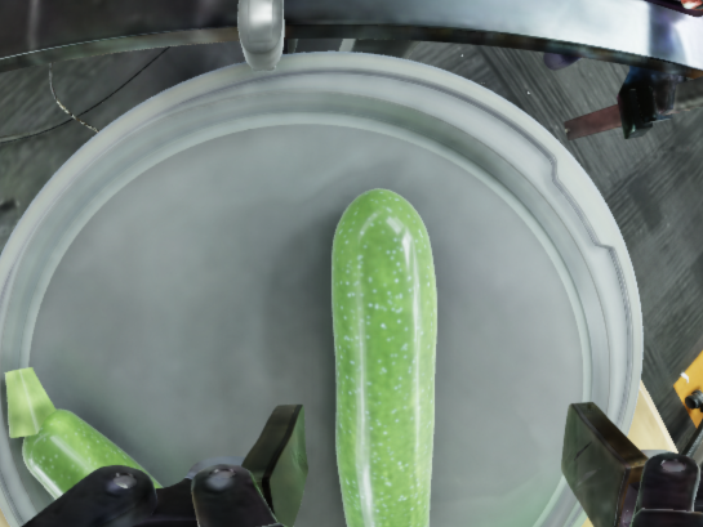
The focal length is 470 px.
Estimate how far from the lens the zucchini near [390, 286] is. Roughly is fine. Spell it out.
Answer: Seventeen centimetres.
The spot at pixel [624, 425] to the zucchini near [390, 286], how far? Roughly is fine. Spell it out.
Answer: Seventeen centimetres.
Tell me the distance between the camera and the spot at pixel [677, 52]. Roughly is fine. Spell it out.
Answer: Twenty-two centimetres.
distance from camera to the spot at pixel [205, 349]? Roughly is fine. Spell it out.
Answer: Twenty centimetres.
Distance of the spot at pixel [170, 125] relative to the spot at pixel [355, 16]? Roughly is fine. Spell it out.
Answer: Nine centimetres.
